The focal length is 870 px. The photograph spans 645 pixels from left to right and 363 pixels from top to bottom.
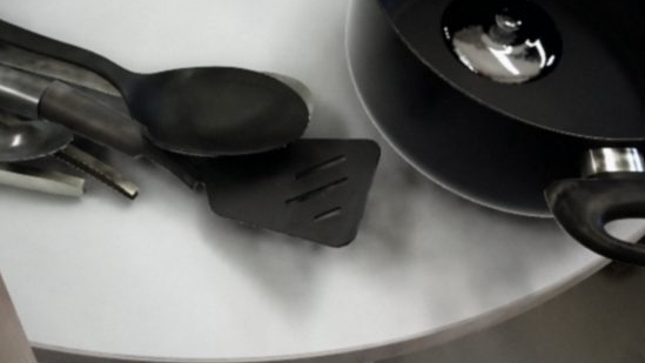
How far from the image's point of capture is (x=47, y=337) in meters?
0.455

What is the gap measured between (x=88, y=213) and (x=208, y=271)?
7.8 cm

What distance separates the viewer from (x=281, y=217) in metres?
0.473

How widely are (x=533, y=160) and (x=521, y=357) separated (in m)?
0.881

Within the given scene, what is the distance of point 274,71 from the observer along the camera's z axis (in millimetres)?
570

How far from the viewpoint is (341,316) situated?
48.3 centimetres

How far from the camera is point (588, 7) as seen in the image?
63.3 centimetres

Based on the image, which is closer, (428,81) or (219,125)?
(428,81)

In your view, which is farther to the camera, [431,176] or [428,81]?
[431,176]

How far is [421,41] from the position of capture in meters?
0.596

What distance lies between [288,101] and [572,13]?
24.6 centimetres

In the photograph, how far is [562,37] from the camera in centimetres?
61.5

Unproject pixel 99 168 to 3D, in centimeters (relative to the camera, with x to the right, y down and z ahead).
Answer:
(-12.7, -0.7, 49.5)

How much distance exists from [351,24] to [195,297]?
18.8 centimetres

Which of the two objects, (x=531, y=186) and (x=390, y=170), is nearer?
(x=531, y=186)

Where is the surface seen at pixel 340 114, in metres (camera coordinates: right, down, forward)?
(0.011, -0.043, 0.558)

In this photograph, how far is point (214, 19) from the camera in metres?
0.587
